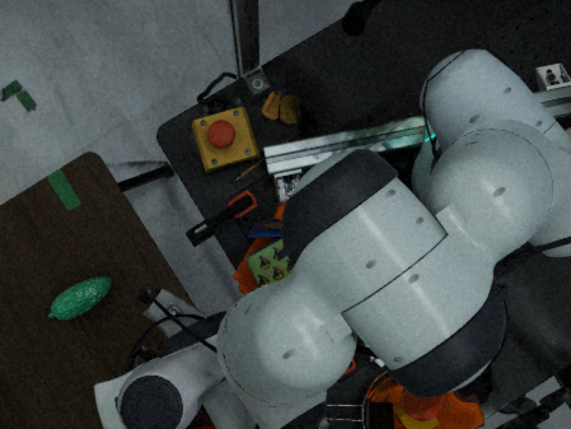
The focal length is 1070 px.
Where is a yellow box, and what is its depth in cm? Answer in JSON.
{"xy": [225, 149], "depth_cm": 148.5}
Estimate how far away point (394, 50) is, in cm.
156.7
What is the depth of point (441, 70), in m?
1.14
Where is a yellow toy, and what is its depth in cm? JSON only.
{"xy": [270, 105], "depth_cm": 153.5}
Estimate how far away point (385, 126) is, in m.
1.50
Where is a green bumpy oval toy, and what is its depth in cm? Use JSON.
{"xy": [75, 299], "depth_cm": 151.0}
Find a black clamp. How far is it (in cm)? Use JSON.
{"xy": [195, 233], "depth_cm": 148.5}
